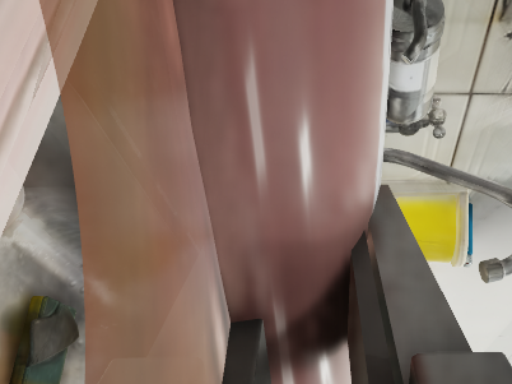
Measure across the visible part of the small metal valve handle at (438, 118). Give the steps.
Real size ≈ 4.9 cm
Endpoints: (438, 96), (438, 139)
Size in the image = 139 - 96 = 43 px
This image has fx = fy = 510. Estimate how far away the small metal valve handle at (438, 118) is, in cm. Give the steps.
Distance from the camera = focal length · real size / size in the image = 510 · 4.9 / 43 = 58.1 cm
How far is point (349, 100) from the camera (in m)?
0.044
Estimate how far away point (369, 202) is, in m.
0.064
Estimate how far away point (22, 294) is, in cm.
66.0
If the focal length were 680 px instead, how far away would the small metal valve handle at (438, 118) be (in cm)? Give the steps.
Distance from the camera = focal length · real size / size in the image = 680 · 4.9 / 43 = 77.5 cm
